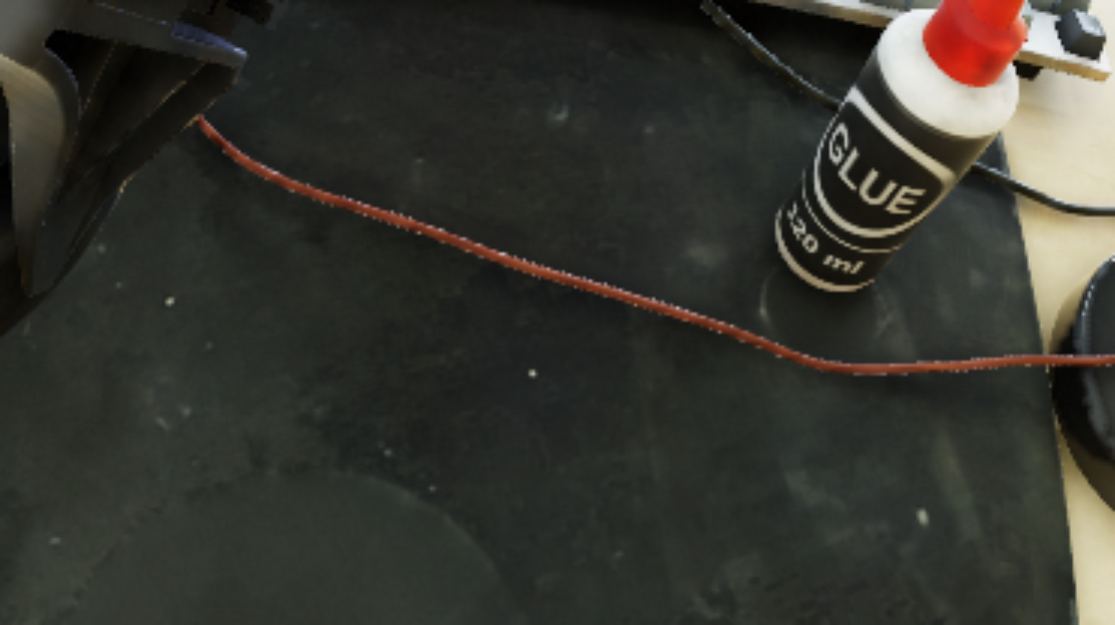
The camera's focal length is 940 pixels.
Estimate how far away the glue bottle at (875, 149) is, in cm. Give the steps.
Physical size: about 4.0 cm
Edge pixels: (832, 120), (945, 198)
Size in pixels = sqrt((945 - 832)^2 + (198 - 120)^2) = 137 px
Depth = focal length * physical size / size in pixels = 940 * 4.0 / 137 = 27.4 cm
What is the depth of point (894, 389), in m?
0.302
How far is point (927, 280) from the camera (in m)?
0.325
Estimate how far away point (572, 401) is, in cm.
28.1
